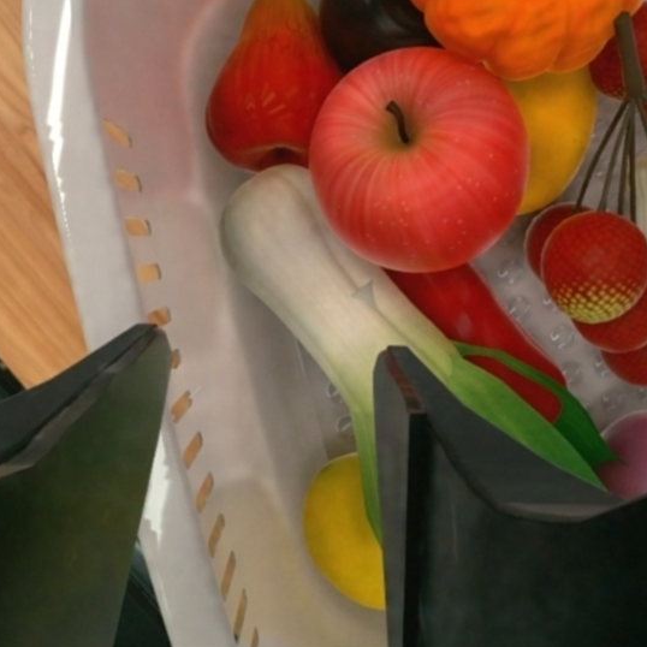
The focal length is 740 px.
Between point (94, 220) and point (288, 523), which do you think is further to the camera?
point (288, 523)

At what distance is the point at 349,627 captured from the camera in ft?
1.05

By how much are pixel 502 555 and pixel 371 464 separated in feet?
0.72

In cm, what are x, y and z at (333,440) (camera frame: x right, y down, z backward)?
(0.5, 5.5, -34.9)

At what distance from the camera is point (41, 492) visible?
0.275 ft

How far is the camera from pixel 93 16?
18.8 centimetres

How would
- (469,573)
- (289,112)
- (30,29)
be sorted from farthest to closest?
(289,112)
(30,29)
(469,573)

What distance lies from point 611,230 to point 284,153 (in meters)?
0.13

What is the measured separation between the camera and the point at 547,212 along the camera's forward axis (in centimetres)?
31.6

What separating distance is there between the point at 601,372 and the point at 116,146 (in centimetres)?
25.5

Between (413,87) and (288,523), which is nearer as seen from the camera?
(413,87)

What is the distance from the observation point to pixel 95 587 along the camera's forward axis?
109 mm

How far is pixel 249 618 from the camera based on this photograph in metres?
0.23

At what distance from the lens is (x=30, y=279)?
0.33 m

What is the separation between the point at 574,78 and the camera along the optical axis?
0.28 metres

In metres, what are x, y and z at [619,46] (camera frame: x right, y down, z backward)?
(0.097, -0.091, -0.239)

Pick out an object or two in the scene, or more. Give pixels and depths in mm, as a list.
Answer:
- red apple [423, 140]: 235 mm

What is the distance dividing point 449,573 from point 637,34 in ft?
0.80
